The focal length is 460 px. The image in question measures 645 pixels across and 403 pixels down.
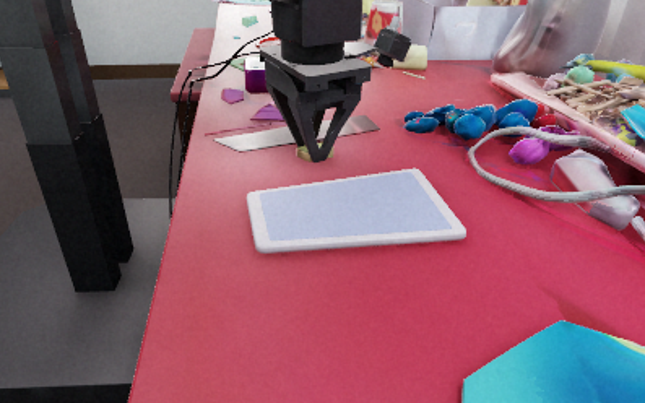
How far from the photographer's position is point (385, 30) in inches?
17.49

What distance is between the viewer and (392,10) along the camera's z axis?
0.757 metres

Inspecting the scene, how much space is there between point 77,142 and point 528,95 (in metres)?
0.745

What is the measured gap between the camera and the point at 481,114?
48.6cm

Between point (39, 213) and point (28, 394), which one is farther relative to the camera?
point (39, 213)

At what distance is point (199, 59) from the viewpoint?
1.644 meters

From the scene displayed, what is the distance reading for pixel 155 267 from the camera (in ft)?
3.511

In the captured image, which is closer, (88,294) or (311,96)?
(311,96)

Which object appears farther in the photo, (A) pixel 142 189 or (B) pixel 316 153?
(A) pixel 142 189

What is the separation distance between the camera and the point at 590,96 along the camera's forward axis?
520 mm

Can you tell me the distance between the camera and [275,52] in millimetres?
423

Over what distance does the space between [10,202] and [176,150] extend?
668 mm

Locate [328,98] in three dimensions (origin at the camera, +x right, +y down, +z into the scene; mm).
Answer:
(6, -91, 402)

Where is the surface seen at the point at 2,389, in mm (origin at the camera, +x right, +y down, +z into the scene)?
(-546, 318, 803)

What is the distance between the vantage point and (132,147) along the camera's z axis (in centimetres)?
213.1

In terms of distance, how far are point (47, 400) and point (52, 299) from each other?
0.225 m

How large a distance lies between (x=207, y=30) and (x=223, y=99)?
5.328 ft
